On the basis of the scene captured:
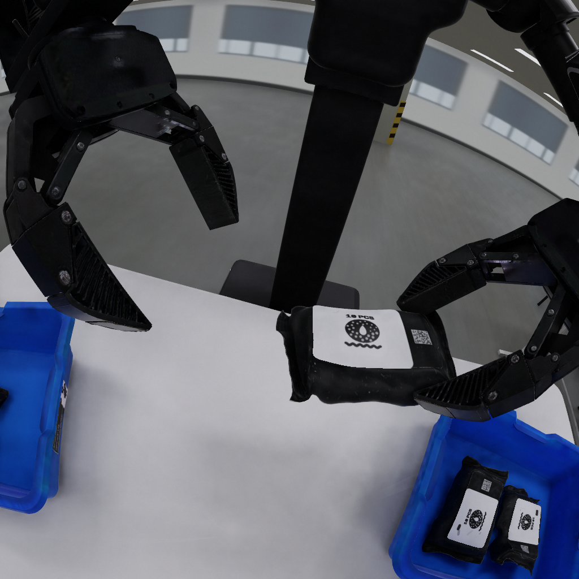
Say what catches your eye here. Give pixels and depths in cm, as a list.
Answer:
- black packet (457, 530): 22.2 cm

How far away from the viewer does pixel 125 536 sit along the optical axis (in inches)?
7.73

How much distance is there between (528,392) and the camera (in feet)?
0.382

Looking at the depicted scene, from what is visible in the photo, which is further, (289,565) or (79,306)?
(289,565)

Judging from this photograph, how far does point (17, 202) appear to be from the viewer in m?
0.075

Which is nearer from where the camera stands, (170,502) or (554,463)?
(170,502)

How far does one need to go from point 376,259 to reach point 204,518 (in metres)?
1.892

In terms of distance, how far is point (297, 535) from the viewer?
23.6 centimetres

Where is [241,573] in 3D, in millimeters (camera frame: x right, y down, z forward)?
(-47, 276, 198)

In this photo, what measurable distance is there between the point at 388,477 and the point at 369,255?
178.0 centimetres

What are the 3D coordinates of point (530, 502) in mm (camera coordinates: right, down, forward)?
(329, 291, 240)

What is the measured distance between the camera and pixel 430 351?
0.587ft

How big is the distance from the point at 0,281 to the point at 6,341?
0.568ft

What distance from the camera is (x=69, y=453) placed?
0.237 meters

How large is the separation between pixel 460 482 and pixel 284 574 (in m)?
0.225

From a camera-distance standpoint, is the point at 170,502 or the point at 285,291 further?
the point at 285,291

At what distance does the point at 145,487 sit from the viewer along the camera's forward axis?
0.241 metres

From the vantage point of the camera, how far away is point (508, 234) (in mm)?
180
